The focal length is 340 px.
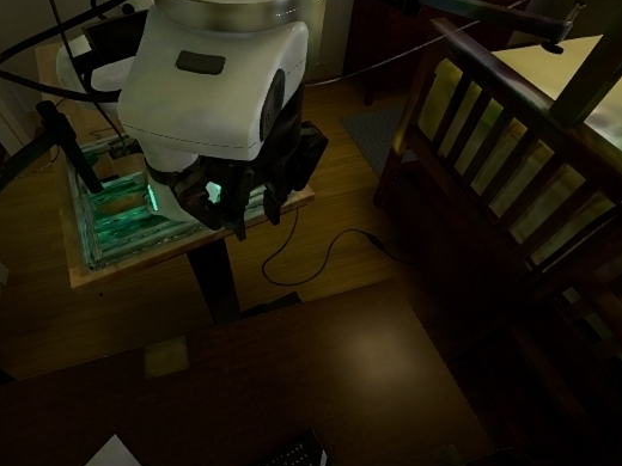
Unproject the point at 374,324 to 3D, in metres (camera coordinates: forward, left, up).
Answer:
(0.694, -0.118, -0.181)

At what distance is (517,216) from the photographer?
1113 millimetres

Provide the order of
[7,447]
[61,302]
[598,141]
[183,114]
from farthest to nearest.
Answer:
[61,302], [598,141], [7,447], [183,114]

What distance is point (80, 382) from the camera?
57.0 cm

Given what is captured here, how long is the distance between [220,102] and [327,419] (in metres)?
0.578

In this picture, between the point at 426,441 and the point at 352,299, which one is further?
the point at 352,299

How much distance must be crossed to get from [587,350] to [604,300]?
0.714ft

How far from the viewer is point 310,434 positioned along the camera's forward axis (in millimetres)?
539

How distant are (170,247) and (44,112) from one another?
36.1 cm

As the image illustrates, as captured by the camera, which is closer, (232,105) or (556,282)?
(232,105)

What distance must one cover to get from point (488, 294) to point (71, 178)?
55.21 inches

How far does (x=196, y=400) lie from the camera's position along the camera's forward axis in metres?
0.573

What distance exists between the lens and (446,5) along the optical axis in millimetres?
626

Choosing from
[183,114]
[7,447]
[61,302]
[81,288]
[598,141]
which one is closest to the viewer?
[183,114]

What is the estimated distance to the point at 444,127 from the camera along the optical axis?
1.316m

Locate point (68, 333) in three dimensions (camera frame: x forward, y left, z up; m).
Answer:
(1.362, 1.075, -0.447)

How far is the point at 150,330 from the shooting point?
55.63 inches

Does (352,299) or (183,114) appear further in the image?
(352,299)

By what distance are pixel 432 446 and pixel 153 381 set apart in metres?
0.482

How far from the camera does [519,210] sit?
109.7 centimetres

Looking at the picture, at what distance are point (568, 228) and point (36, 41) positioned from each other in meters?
1.181

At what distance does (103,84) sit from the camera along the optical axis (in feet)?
1.515

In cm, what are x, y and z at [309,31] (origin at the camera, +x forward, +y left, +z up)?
(16.5, 0.3, 9.7)
